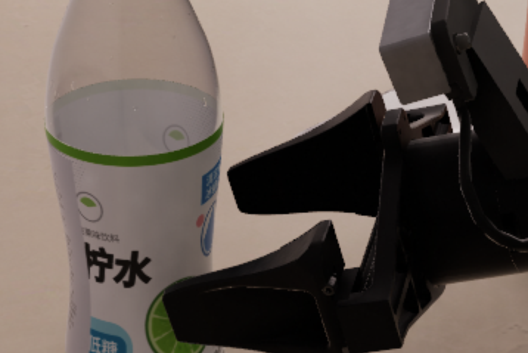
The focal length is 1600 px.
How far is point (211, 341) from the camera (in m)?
0.597
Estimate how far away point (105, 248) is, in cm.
61.0
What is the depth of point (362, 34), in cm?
104.0
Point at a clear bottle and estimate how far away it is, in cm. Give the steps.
Pixel: (145, 70)
Edges: (57, 197), (217, 190)
Apparent span = sqrt((217 - 57)**2 + (197 - 190)**2) = 160 px
Actual span ~ 6.1 cm
Distance from the camera = focal length * actual span / apparent span = 1600 * 6.1 / 160 = 61.0 cm
